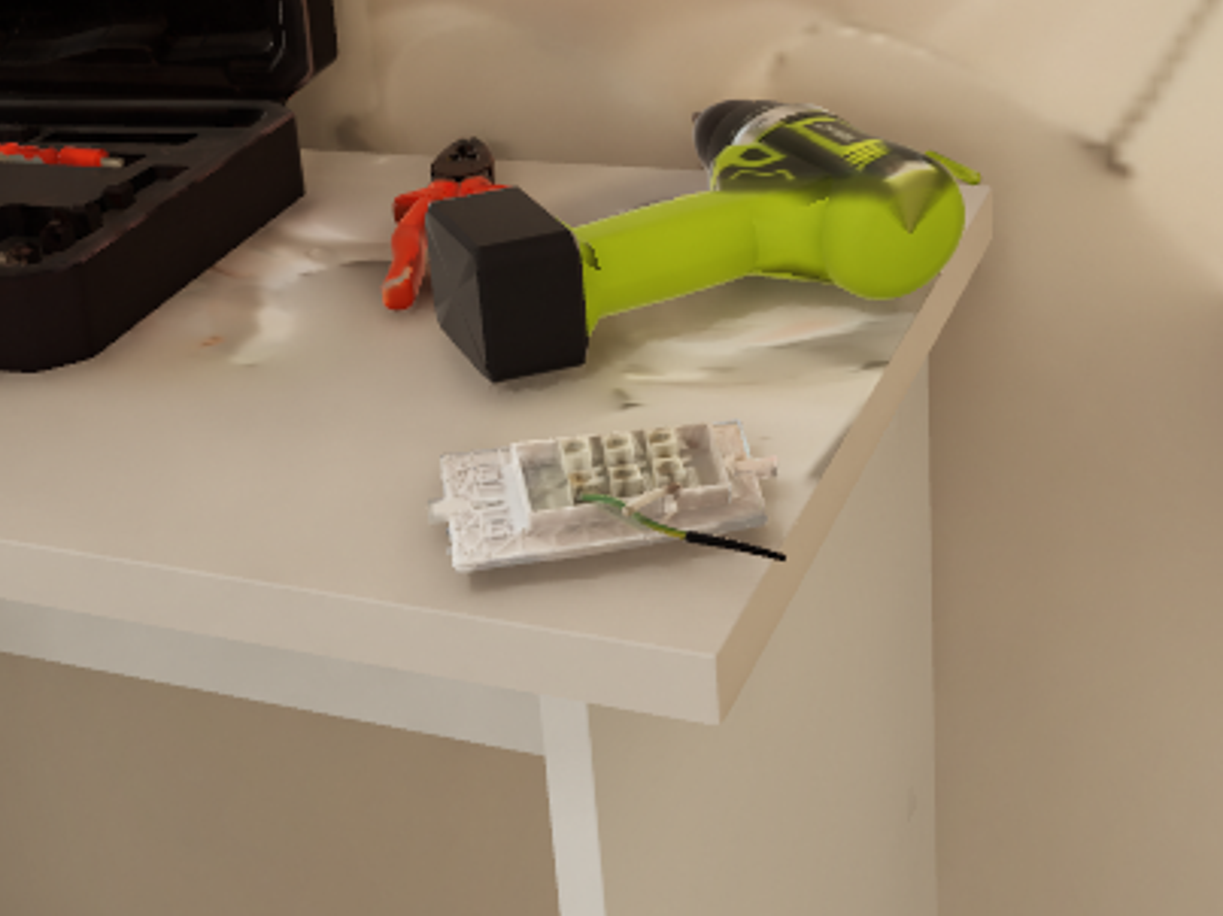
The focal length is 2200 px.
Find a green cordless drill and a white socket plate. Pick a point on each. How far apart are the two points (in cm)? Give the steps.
Green cordless drill: at (787, 213), depth ≈ 89.8 cm
White socket plate: at (590, 495), depth ≈ 73.6 cm
Offset across the image ≈ 14.3 cm
Depth offset = 89.8 - 73.6 = 16.2 cm
Distance = sqrt(offset across the image^2 + depth offset^2) = sqrt(14.3^2 + 16.2^2) = 21.6 cm
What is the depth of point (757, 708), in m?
0.901
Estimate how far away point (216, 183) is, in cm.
105.1
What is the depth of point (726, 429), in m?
0.792
